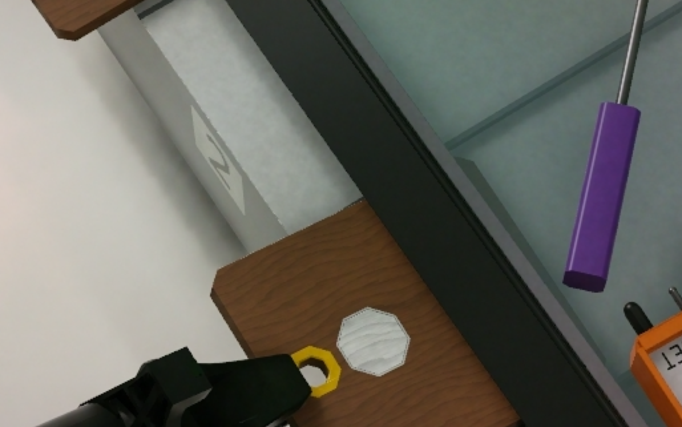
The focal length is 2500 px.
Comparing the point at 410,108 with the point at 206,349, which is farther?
the point at 206,349

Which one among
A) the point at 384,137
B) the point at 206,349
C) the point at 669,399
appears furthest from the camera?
the point at 206,349

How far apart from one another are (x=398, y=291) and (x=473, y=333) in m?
0.038

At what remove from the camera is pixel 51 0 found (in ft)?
3.747

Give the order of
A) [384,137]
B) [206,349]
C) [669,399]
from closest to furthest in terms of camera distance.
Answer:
[669,399], [384,137], [206,349]

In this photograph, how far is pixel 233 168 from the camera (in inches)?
44.96

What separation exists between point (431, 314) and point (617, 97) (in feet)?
0.409

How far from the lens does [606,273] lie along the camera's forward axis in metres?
1.049

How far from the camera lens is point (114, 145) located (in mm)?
1247

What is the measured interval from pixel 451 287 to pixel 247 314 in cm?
8.8

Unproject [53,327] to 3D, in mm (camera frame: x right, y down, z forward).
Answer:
(-139, 55, 1211)

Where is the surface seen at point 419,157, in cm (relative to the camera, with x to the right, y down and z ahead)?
(3.4, -2.4, 108.7)

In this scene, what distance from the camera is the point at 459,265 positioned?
1.074m

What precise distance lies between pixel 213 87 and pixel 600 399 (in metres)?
0.233

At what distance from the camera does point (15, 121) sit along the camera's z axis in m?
1.251

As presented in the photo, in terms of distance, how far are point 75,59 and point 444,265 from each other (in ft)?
0.913

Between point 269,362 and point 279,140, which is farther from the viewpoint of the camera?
point 279,140

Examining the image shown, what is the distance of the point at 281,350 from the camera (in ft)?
3.468

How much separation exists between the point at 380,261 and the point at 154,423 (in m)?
0.156

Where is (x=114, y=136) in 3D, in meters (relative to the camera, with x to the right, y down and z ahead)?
(-0.113, -0.038, 1.249)

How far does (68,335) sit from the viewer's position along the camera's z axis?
1209 mm

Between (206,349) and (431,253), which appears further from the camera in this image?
(206,349)

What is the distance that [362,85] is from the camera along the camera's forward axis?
1.101m
